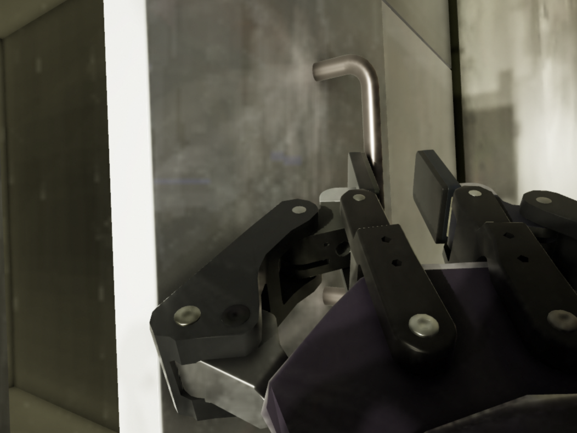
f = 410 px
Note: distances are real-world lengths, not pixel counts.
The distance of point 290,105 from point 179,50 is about 0.054 meters.
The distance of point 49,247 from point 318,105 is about 0.383 meters.
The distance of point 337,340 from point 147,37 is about 0.091 meters.
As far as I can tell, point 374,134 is 0.160 meters from the camera.
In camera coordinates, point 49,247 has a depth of 0.445 meters.
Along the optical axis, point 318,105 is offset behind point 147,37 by 0.069 meters.
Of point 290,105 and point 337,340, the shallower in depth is point 337,340.
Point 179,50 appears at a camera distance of 0.118 meters.
